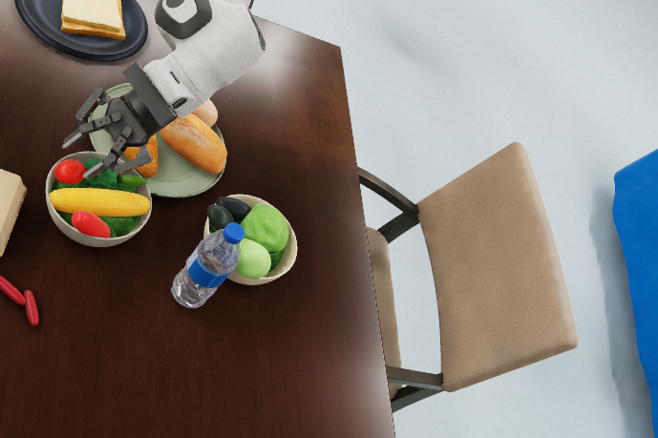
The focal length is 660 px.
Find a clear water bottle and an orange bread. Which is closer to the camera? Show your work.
Clear water bottle: at (209, 266), depth ≈ 96.3 cm
Orange bread: at (199, 151), depth ≈ 118.9 cm
Compare the depths: 96.3 < 118.9
Closer to the camera: clear water bottle
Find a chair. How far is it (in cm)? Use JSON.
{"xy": [482, 323], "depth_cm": 144.3}
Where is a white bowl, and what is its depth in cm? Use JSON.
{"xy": [83, 158], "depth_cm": 107.7}
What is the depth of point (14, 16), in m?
1.242
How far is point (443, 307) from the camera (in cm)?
155.6
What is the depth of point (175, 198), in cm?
116.6
